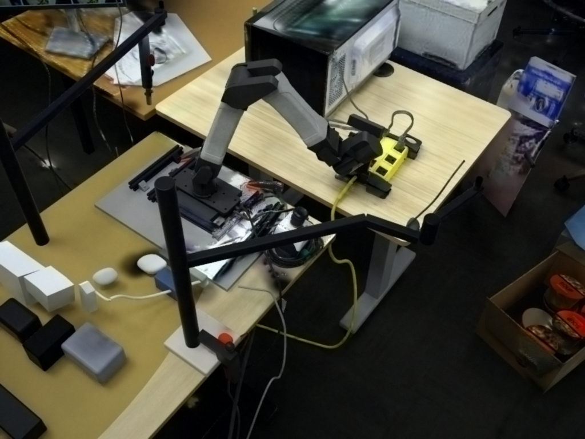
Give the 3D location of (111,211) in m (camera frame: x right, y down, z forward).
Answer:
(-0.486, -0.021, 1.678)

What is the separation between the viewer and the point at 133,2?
102.25 inches

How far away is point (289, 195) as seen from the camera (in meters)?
2.773

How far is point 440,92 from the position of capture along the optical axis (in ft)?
6.757

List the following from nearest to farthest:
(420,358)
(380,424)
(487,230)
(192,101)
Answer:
(192,101) < (380,424) < (420,358) < (487,230)

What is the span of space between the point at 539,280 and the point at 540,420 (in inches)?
23.21

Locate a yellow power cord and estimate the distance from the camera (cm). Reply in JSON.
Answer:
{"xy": [355, 307], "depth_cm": 209.5}

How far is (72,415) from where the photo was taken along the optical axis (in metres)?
1.309

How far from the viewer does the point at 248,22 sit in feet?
6.049

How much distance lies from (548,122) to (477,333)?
0.869 m

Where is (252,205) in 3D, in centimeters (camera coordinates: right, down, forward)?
(-10.8, -3.8, 168.1)

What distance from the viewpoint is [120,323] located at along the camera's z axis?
1460mm

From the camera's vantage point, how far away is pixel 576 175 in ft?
9.569

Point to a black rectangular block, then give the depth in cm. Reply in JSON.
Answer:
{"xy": [38, 347], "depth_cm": 134.5}

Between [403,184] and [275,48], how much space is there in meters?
0.546

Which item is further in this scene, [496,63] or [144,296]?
[496,63]

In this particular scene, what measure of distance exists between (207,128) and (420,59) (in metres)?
0.891

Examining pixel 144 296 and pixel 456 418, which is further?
pixel 456 418

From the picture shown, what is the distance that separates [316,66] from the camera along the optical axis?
1.787 m
